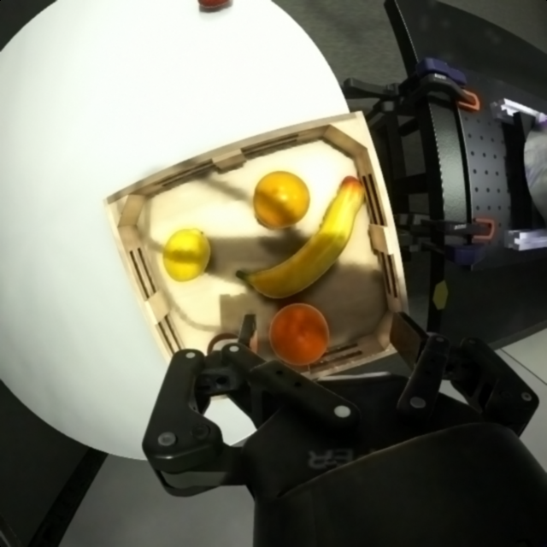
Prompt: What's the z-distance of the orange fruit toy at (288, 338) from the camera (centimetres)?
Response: 27.4 centimeters

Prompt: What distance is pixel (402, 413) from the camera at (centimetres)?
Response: 6.7 centimeters

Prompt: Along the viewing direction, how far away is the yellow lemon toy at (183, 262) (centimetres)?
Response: 26.7 centimeters

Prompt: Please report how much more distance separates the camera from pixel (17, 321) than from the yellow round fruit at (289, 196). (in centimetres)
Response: 10.7 centimeters

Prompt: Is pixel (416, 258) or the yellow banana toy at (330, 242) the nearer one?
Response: The yellow banana toy at (330, 242)

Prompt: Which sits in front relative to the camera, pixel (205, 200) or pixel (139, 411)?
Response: Pixel (205, 200)

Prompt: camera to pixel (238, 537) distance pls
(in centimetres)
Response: 54.5 centimeters

